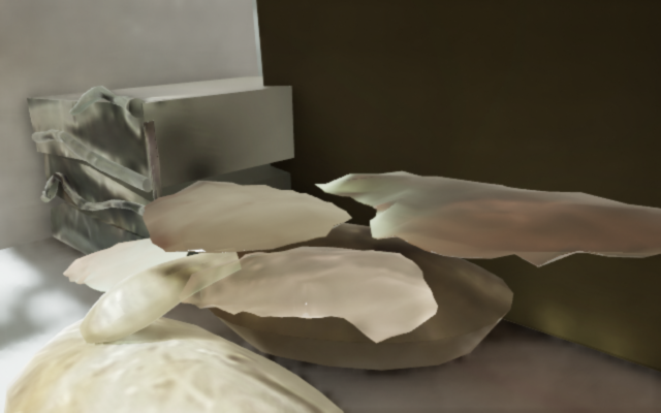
depth of the spot at pixel (605, 93)
Use m.
0.214

How far away from the viewer does the silver-grey packet at (114, 127) sit in m?
0.311

Is the spot at pixel (529, 68) at a shallower depth than the spot at pixel (33, 410)? (yes/no)
No

